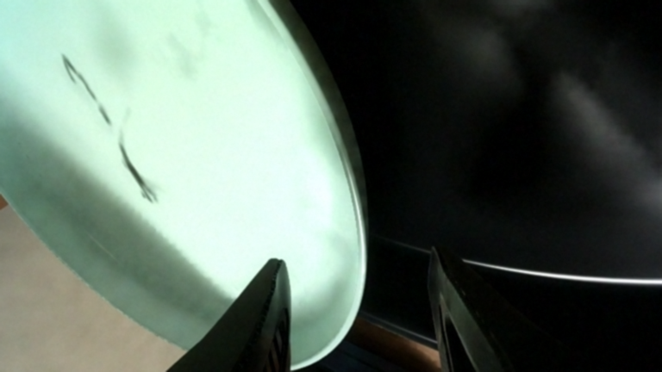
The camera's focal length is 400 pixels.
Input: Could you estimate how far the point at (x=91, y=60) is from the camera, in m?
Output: 0.134m.
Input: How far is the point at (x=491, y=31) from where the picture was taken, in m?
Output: It's 0.074m away.
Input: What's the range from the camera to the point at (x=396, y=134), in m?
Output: Around 0.104m.
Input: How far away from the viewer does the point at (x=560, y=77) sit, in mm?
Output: Roughly 73mm.
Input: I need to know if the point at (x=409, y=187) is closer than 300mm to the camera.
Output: yes
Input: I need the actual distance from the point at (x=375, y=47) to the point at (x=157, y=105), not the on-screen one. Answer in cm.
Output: Looks like 7.8cm.
